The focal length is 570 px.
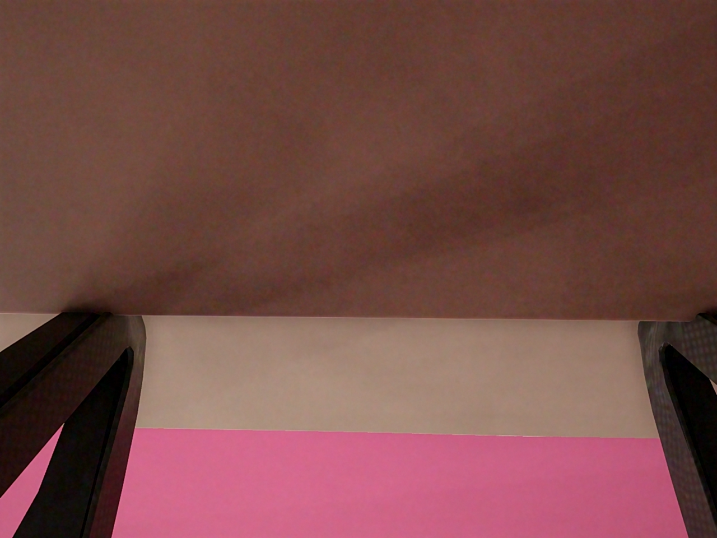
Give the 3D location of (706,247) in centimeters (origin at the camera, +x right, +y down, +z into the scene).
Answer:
(4.9, -0.3, 8.0)

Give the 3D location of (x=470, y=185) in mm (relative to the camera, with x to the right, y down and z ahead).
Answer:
(14, -11, 73)

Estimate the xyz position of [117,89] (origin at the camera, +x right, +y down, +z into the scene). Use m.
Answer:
(-0.027, -0.020, 0.065)

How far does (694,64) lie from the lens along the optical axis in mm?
62

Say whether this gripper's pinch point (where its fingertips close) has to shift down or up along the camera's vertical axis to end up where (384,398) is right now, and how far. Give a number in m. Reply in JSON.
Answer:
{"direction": "down", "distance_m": 0.023}

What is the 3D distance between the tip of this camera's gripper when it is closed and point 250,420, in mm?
61

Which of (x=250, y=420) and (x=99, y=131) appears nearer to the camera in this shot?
(x=99, y=131)

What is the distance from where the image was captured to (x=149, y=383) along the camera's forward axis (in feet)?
0.448

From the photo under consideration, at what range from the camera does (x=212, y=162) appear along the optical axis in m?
0.072

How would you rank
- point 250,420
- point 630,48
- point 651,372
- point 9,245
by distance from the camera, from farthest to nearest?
point 250,420 > point 651,372 > point 9,245 > point 630,48

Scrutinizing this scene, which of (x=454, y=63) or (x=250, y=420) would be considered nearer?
(x=454, y=63)

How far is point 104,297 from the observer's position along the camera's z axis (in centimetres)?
8.9

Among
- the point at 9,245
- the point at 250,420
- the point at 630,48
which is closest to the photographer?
the point at 630,48

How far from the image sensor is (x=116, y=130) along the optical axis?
6.9 centimetres

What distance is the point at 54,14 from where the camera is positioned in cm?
5.9

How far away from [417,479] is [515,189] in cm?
19.3

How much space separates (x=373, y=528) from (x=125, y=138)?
0.252m

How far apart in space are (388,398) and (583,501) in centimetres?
16.1

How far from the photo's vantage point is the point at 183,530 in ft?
0.924

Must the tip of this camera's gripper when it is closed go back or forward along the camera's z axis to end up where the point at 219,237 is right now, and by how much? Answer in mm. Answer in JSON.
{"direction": "back", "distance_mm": 28}

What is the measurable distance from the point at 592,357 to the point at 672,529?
0.664 feet

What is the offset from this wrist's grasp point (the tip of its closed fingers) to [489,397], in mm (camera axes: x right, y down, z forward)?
(24, 22, 30)

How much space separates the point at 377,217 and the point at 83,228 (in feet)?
0.135

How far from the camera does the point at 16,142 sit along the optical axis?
7.0cm

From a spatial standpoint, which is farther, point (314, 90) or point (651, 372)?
point (651, 372)

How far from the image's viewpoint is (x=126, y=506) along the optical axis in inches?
10.37

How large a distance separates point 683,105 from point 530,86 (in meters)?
0.018
